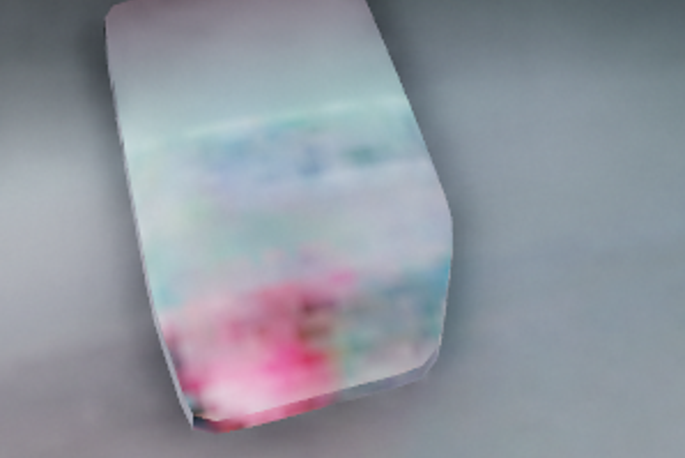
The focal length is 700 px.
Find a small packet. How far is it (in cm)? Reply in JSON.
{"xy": [355, 238], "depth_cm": 8.4}
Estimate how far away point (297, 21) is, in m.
0.095
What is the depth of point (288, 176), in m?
0.086
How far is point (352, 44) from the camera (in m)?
0.094
